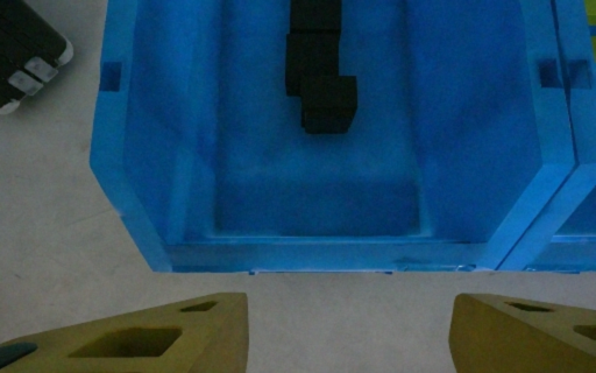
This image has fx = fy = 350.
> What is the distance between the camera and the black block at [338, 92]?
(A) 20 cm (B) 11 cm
A
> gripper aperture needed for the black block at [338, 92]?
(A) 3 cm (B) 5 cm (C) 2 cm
A
